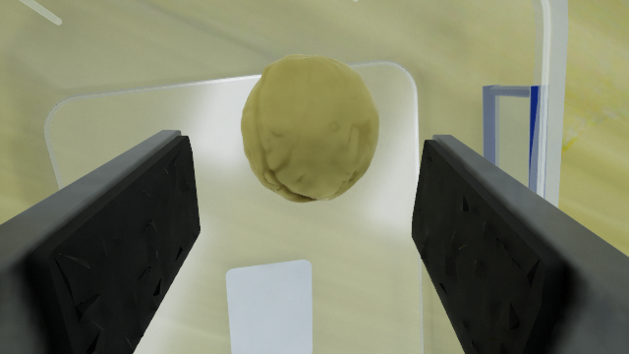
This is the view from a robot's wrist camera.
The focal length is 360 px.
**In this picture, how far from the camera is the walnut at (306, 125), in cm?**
about 8.1 cm

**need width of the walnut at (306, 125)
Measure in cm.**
about 3.5 cm

